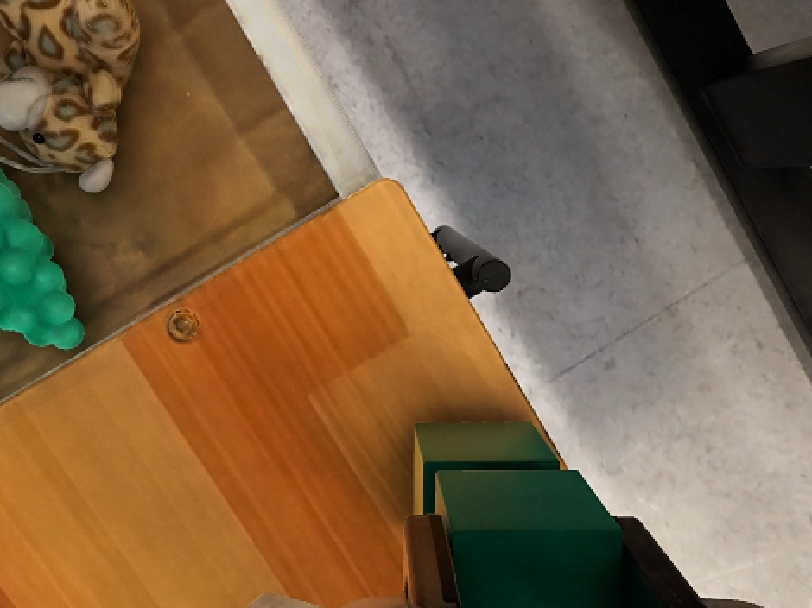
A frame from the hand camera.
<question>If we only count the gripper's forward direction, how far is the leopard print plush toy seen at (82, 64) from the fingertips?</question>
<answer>11.4 centimetres</answer>
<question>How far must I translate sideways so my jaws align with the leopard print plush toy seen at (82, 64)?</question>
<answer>left 11.2 centimetres</answer>
